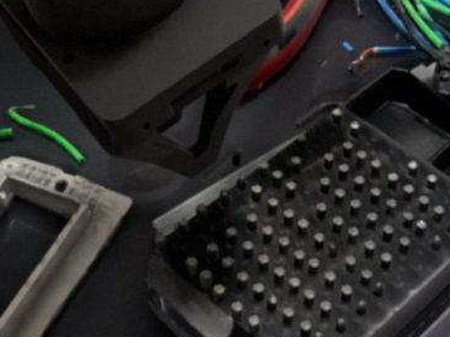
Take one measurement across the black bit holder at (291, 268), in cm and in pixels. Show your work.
Actual size ≈ 9.2 cm
Opposite edges: (288, 145), (418, 324)
Size in pixels = √((418 - 288)² + (324 - 145)²) = 221 px
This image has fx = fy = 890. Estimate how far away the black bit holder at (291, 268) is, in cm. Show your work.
Distance from the camera = focal length × actual size / size in pixels = 890 × 9.2 / 221 = 37.0 cm
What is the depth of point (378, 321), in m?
0.33
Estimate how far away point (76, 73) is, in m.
0.27
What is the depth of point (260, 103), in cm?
46.4
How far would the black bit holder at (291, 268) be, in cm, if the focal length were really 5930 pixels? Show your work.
Distance from the camera = focal length × actual size / size in pixels = 5930 × 9.2 / 221 = 246.9 cm
